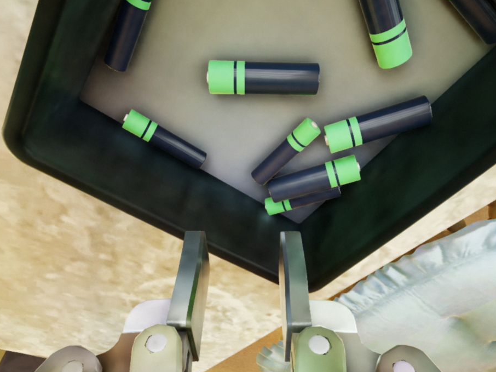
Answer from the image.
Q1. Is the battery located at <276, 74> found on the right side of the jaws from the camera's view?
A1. yes

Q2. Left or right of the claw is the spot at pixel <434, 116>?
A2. Should be right.

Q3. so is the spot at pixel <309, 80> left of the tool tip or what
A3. no

